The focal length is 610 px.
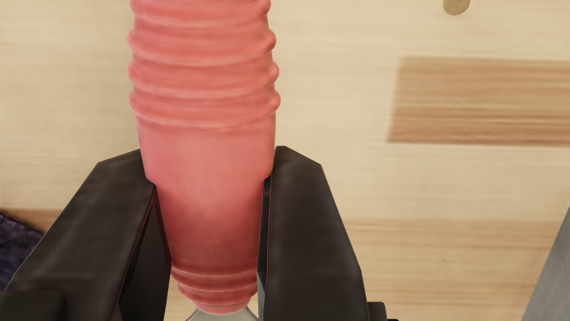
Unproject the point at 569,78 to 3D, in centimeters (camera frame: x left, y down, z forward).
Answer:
(-8.1, -2.3, 17.3)

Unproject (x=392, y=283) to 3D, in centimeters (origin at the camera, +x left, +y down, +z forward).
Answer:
(-4.0, 4.6, 22.6)

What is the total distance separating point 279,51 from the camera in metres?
0.167

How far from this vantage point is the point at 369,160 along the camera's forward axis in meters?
0.190

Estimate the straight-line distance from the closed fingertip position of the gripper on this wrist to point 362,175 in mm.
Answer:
85

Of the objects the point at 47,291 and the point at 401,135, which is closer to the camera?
the point at 47,291

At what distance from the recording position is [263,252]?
8.7cm

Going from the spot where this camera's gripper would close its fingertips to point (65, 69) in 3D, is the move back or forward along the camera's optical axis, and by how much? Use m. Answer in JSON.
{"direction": "forward", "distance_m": 0.052}

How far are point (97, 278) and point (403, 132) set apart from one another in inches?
4.70

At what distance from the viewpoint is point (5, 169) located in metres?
0.190

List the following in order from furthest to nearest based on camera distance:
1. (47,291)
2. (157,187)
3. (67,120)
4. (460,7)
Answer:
(67,120) > (460,7) > (157,187) > (47,291)

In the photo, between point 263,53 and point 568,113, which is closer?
point 263,53

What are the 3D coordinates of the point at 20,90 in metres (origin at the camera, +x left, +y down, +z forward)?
(0.075, -0.020, 0.173)

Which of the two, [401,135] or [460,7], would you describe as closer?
[460,7]

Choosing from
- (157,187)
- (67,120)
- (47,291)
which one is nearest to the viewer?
(47,291)

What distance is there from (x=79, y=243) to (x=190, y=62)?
0.104 feet

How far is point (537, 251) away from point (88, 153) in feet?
0.515

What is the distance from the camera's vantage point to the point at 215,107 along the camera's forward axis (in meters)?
0.091

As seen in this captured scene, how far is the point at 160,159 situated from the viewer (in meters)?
0.098

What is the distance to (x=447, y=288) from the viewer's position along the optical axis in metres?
0.228

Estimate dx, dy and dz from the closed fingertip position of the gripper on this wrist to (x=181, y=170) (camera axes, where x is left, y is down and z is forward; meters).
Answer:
(0.003, -0.004, -0.019)

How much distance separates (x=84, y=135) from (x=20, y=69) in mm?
26

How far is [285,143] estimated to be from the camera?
0.186 meters

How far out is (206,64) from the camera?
86mm

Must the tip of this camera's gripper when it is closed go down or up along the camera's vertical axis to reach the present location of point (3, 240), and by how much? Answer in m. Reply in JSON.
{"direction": "down", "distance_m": 0.020}

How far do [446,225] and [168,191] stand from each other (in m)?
0.131

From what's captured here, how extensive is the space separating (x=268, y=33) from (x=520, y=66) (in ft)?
0.348
